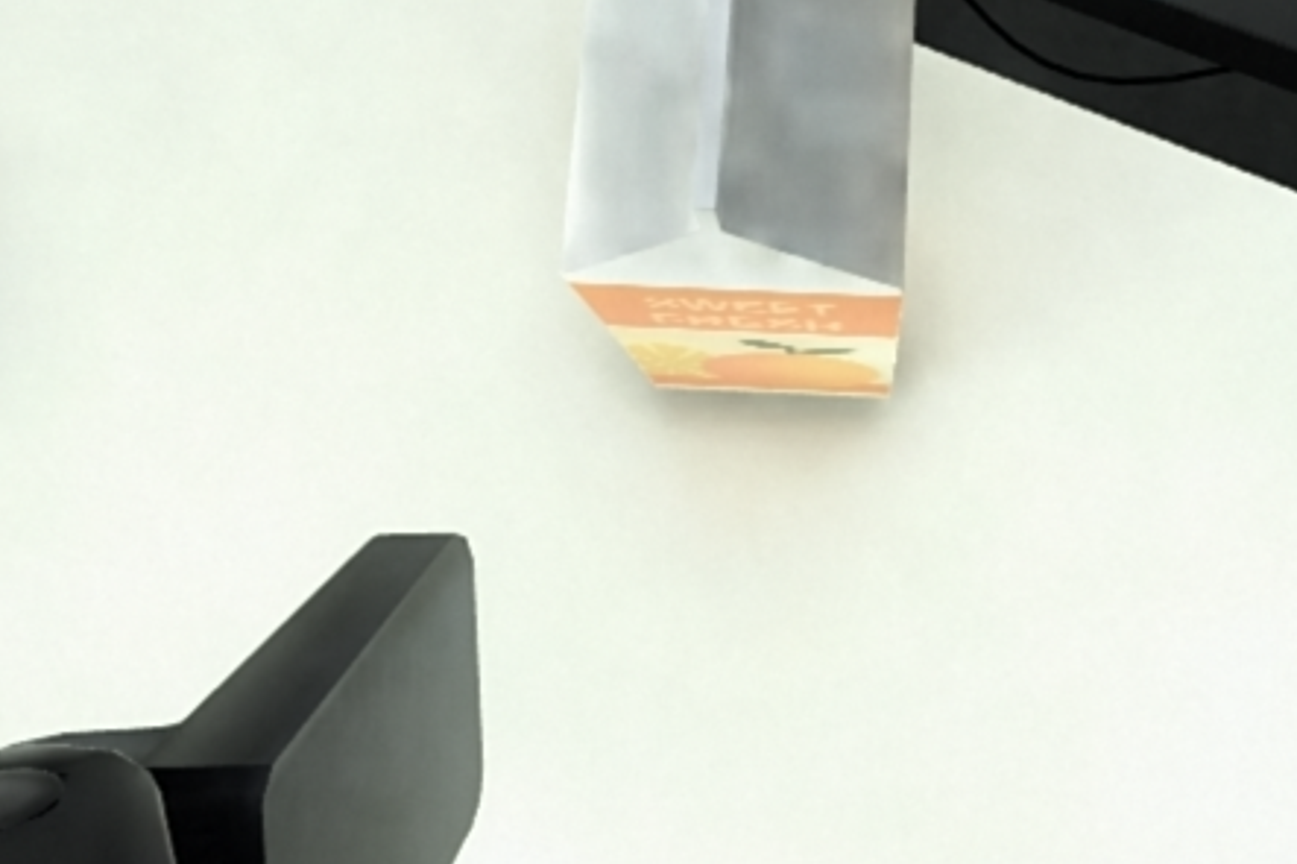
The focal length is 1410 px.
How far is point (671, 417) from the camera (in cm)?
23.5
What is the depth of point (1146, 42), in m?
1.08
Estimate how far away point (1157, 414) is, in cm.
23.4
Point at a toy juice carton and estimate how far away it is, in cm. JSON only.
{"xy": [695, 77], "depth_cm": 14.6}
